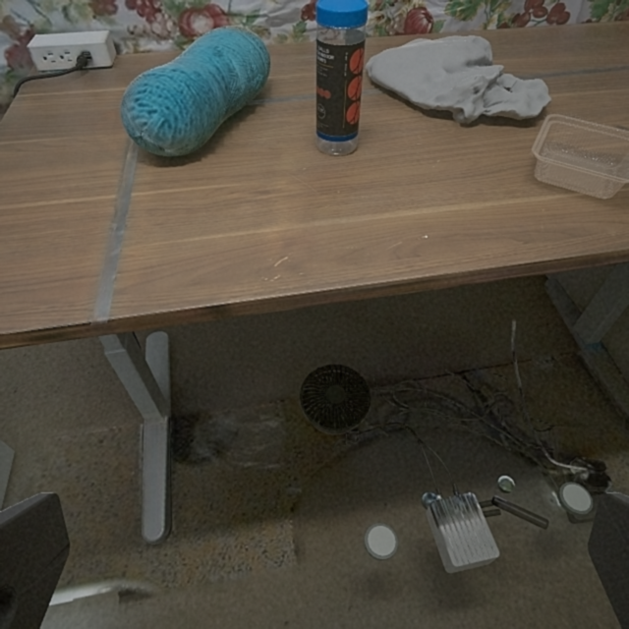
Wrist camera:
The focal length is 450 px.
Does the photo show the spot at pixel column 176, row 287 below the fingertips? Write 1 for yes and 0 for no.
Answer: 0
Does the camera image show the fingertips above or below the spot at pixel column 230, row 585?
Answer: above
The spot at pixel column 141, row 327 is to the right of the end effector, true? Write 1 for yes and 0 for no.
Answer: 0
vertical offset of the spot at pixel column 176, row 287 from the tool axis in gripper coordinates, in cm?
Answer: down by 6.9 cm
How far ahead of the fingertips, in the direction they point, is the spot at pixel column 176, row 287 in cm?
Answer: 40.0 cm
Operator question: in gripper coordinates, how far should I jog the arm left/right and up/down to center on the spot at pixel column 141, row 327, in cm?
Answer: left by 18.6 cm / down by 10.6 cm
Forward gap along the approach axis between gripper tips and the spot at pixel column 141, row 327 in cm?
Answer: 37.5 cm
